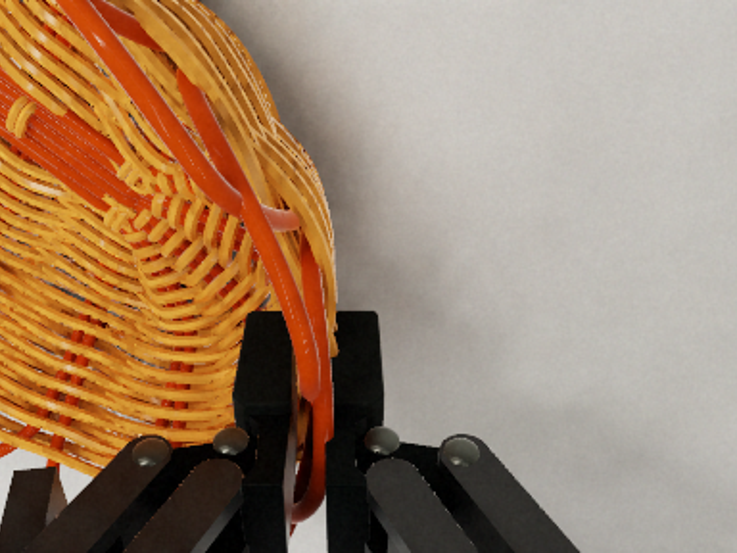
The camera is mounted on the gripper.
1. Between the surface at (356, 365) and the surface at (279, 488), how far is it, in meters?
My estimate is 0.02 meters.
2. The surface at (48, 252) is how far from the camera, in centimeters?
Close to 16 centimeters.
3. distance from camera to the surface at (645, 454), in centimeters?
It's about 14 centimeters away.
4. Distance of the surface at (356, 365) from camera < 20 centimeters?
Yes.
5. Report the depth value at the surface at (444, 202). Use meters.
0.13 meters or so.
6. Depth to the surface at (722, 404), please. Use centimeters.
Looks like 13 centimeters.
